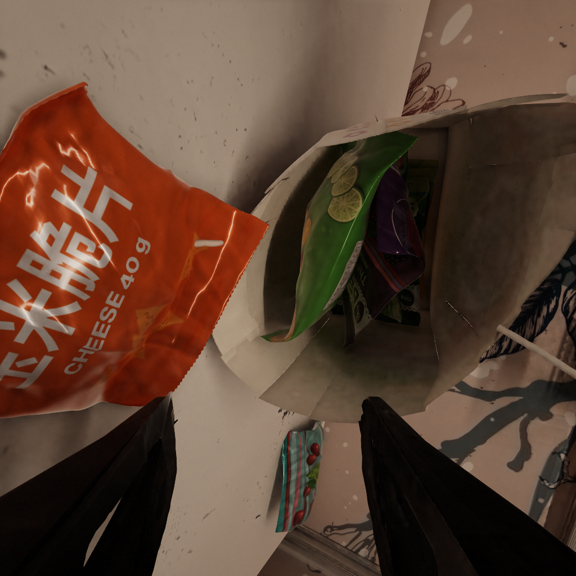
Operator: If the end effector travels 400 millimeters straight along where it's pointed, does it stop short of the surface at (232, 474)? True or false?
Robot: False.
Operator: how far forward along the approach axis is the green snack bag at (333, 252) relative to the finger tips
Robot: It's 15.1 centimeters.
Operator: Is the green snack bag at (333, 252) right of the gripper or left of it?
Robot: That's right.
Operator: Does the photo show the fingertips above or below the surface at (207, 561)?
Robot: In the photo, the fingertips are above the surface at (207, 561).
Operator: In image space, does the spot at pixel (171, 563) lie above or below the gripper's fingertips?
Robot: The spot at pixel (171, 563) appears below the gripper's fingertips in the shot.
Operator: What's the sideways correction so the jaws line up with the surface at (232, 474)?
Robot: 5.2 centimeters to the left.
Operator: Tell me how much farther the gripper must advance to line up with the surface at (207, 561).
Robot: Around 14.3 centimeters to go.
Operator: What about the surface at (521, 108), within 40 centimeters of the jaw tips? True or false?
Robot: True.
